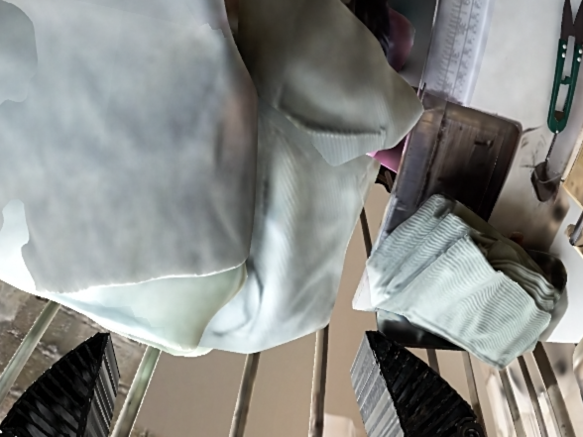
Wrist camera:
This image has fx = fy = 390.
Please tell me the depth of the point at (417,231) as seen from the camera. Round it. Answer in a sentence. Its depth is about 0.34 m.
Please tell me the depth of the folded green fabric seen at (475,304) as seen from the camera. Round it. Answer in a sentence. Its depth is about 0.33 m.
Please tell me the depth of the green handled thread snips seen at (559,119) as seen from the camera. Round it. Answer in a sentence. Its depth is about 0.30 m.
